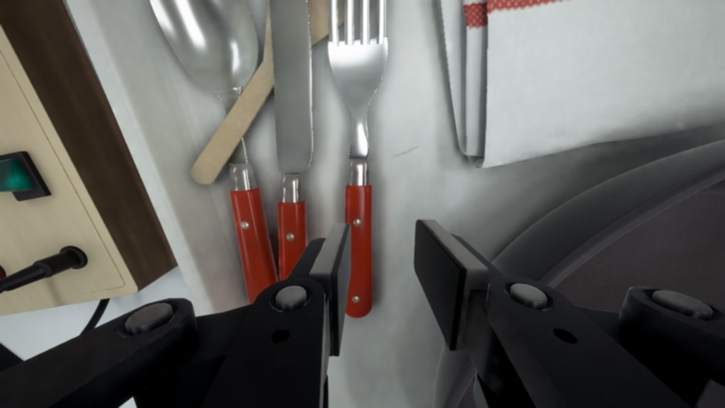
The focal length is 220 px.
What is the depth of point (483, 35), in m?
0.094
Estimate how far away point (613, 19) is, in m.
0.088
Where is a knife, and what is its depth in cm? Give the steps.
Position in the image: (295, 125)
Edges: (276, 140), (313, 139)
Apparent size = sqrt((313 - 276)**2 + (140 - 139)**2) = 37 px
Real size ~ 1.9 cm
Depth = focal length * real size / apparent size = 220 * 1.9 / 37 = 11.3 cm
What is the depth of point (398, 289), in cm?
14.5
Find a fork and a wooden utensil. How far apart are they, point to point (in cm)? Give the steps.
Fork: at (360, 70), depth ~ 11.0 cm
Wooden utensil: at (241, 119), depth ~ 11.1 cm
Gap in the image plane ~ 6.4 cm
Depth gap = 11.1 - 11.0 = 0.1 cm
Total distance = sqrt(gap in the image plane**2 + depth gap**2) = sqrt(6.4**2 + 0.1**2) = 6.4 cm
